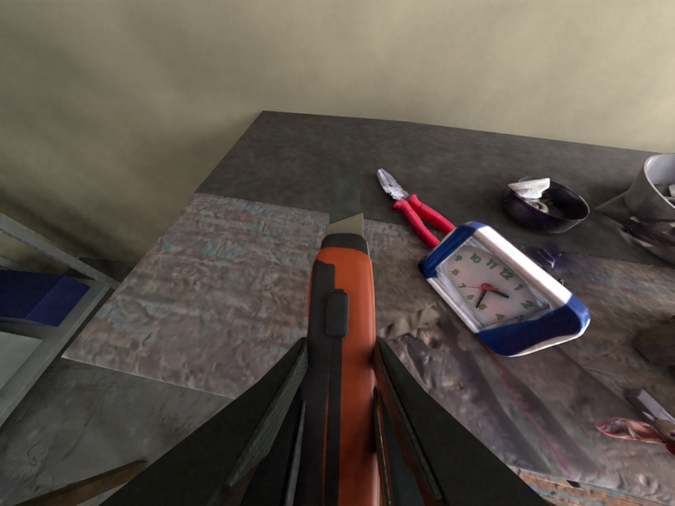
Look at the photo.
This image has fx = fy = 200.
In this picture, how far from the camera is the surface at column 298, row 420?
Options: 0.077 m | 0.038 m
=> 0.077 m
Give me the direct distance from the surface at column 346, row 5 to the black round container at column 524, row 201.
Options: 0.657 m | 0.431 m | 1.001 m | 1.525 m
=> 0.431 m
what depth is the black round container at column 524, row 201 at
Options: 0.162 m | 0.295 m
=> 0.295 m
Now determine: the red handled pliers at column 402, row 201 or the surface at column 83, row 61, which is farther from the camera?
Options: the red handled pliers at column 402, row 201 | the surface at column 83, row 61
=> the surface at column 83, row 61
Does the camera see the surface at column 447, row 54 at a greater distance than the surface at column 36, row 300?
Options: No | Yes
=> No
